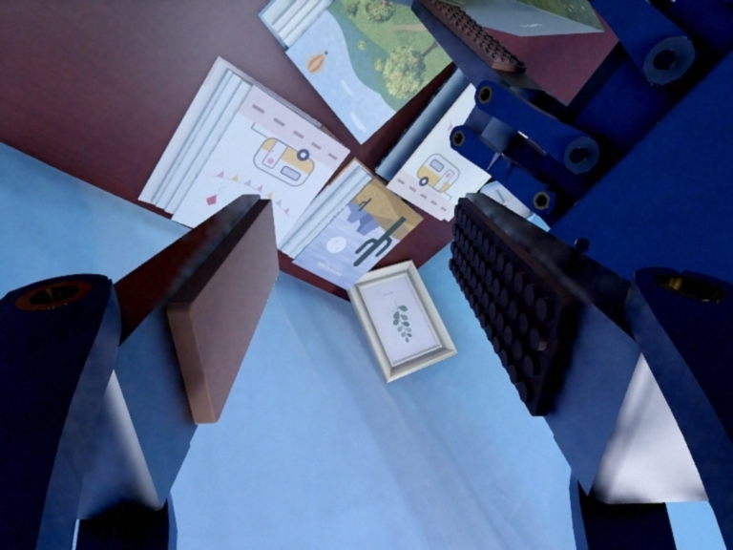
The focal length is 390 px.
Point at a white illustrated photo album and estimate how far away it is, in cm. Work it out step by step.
Location: (218, 165)
Edge pixels: (177, 127), (307, 206)
Size in pixels = √((307 − 177)² + (206 − 127)²) = 152 px
Physical size ≈ 16.2 cm
Depth = focal length × physical size / size in pixels = 390 × 16.2 / 152 = 41.6 cm
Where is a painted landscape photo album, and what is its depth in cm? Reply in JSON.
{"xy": [328, 229], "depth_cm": 56.2}
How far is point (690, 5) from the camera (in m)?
0.09
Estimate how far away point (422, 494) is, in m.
0.46
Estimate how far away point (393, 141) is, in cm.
52.4
